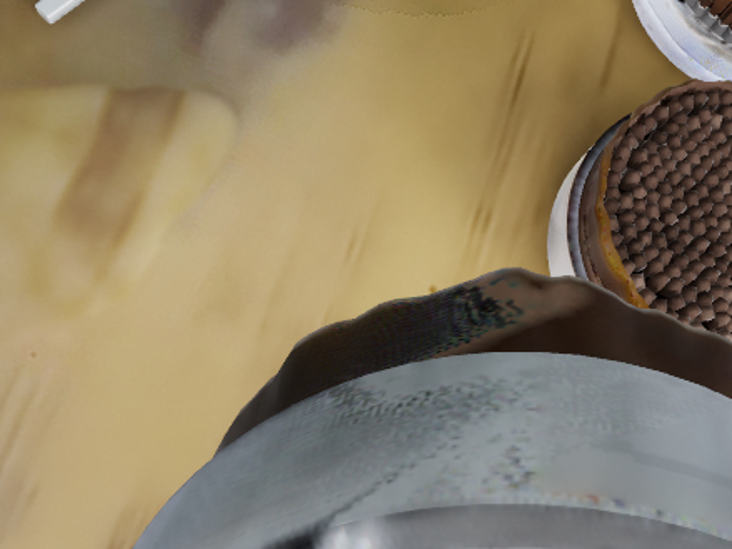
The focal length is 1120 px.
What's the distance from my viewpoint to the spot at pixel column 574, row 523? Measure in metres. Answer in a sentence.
The depth of the spot at pixel column 574, row 523 is 0.073 m.
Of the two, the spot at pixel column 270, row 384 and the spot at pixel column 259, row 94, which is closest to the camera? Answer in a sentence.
Between the spot at pixel column 270, row 384 and the spot at pixel column 259, row 94, the one closer to the camera is the spot at pixel column 270, row 384.
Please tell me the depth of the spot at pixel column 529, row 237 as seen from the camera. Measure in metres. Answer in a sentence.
The image puts the spot at pixel column 529, row 237 at a depth of 0.333 m.
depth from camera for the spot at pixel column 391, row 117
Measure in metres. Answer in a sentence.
The distance from the camera to the spot at pixel column 391, row 117 is 0.337 m.
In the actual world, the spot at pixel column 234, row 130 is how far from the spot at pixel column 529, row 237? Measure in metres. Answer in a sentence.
The straight-line distance between the spot at pixel column 234, row 130 and the spot at pixel column 529, row 237 is 0.091 m.
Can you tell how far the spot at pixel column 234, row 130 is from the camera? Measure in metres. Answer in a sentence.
The camera sees the spot at pixel column 234, row 130 at a depth of 0.331 m.
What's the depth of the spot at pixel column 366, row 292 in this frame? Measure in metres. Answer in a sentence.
The spot at pixel column 366, row 292 is at a depth of 0.324 m.
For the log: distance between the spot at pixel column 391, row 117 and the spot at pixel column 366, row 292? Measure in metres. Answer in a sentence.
The distance separating the spot at pixel column 391, row 117 and the spot at pixel column 366, row 292 is roughly 0.054 m.
